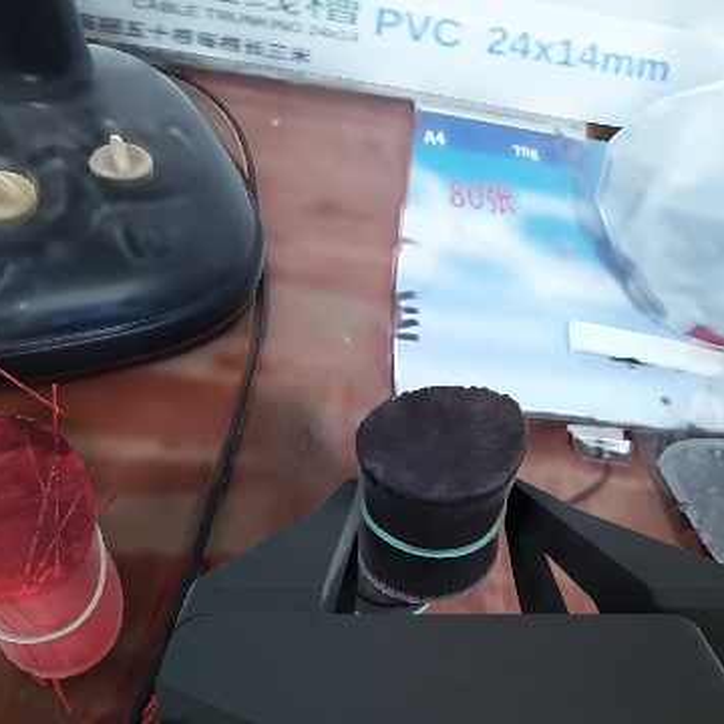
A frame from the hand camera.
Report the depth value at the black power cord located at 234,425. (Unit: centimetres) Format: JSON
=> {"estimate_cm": 28.7}
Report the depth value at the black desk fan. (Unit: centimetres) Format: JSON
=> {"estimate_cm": 29.3}
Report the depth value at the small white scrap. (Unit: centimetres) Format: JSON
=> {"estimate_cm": 31.3}
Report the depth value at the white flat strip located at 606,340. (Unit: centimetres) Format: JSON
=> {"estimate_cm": 35.5}
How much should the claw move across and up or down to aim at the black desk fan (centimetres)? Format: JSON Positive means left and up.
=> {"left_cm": 17.8, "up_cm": 7.2}
